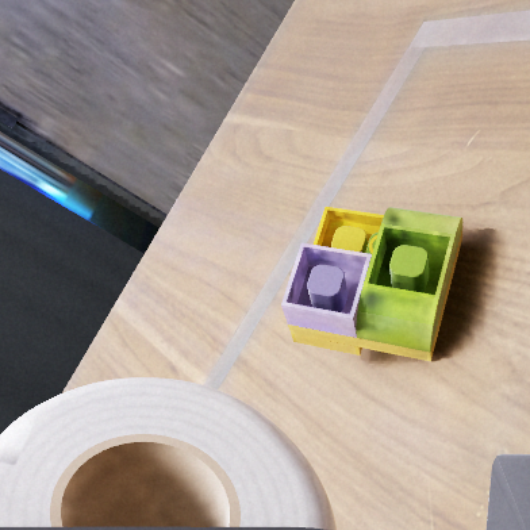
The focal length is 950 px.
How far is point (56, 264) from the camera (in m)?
1.887
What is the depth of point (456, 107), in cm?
49.0
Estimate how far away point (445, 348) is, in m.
0.410
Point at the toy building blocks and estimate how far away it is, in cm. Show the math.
Position in the image: (375, 264)
Opposite edges: (294, 263), (448, 294)
Span in the image = sqrt((448 - 294)^2 + (294 - 263)^2) = 157 px
Actual span: about 6.7 cm
Depth = focal length * actual span / span in the image = 950 * 6.7 / 157 = 40.5 cm
